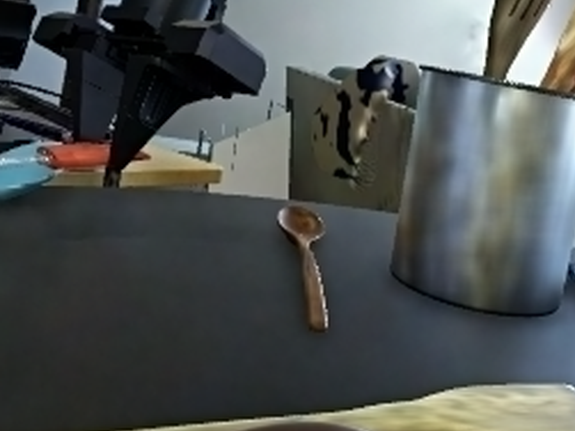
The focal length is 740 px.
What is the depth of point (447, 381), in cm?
37.9
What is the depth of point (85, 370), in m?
0.320
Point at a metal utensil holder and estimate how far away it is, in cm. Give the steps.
Position in the image: (477, 163)
Endpoints: (467, 309), (512, 80)
Span in the image = √((512 − 467)² + (309 − 80)²) = 233 px
True span ≈ 15.7 cm
Depth = focal length × true span / span in the image = 740 × 15.7 / 233 = 49.9 cm
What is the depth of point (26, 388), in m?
0.296
